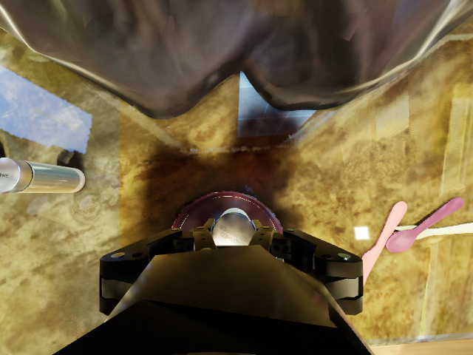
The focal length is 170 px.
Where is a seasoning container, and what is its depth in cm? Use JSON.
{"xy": [52, 174], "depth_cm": 24.4}
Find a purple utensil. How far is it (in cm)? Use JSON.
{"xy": [400, 238], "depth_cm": 28.3}
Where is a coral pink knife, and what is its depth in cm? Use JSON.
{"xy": [390, 225], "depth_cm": 28.8}
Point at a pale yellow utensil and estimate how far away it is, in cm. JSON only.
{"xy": [446, 230], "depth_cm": 28.8}
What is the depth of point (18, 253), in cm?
28.6
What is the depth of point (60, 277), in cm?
28.3
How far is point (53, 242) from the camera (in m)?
0.288
